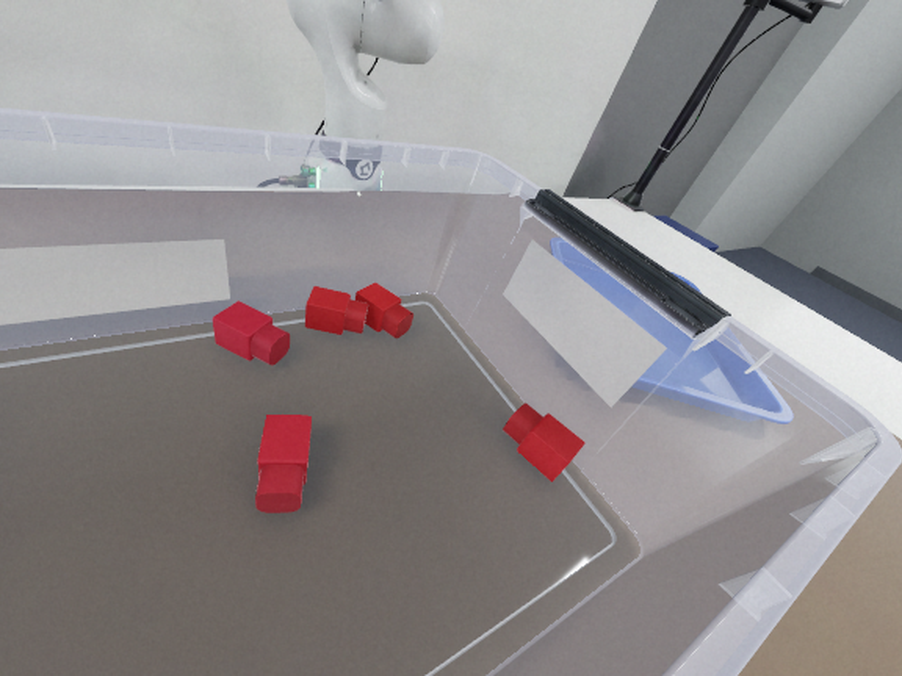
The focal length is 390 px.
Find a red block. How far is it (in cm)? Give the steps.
Position in the image: (279, 487)
Endpoints: (278, 513), (287, 415)
Size in pixels = sqrt((287 - 278)**2 + (513 - 415)**2) = 98 px
Real size ~ 6.4 cm
Depth = focal length * real size / size in pixels = 390 * 6.4 / 98 = 25.5 cm
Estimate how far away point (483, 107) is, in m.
1.372
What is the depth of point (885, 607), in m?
0.325
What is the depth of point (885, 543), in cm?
37.9
